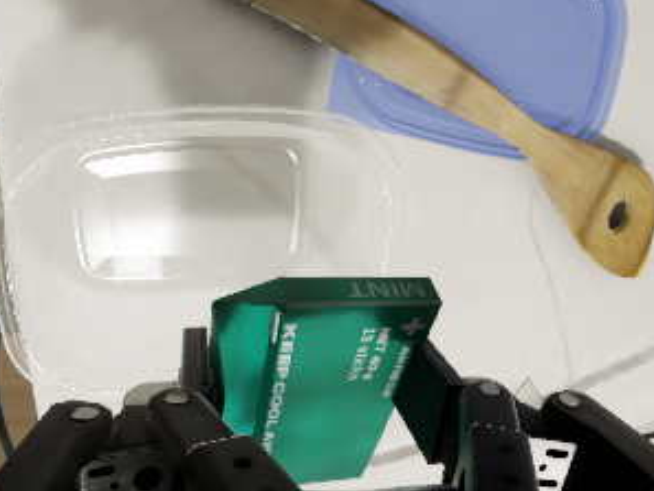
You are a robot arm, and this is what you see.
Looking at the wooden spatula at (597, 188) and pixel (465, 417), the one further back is the wooden spatula at (597, 188).
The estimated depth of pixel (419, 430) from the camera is 149 millimeters.
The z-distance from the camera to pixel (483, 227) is 328 millimeters.
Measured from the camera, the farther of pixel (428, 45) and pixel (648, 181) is pixel (648, 181).
